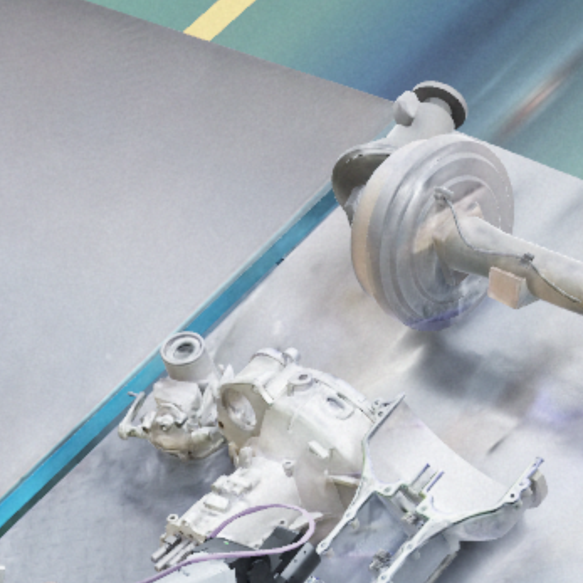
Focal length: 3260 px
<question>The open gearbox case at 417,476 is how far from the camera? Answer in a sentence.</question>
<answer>It's 4.18 m away.</answer>
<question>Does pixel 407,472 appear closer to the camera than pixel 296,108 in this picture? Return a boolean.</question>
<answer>True</answer>
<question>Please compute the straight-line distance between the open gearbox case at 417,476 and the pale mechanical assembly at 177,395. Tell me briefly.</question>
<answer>roughly 0.46 m</answer>
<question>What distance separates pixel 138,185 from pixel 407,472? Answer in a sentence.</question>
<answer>It comes to 0.95 m.</answer>
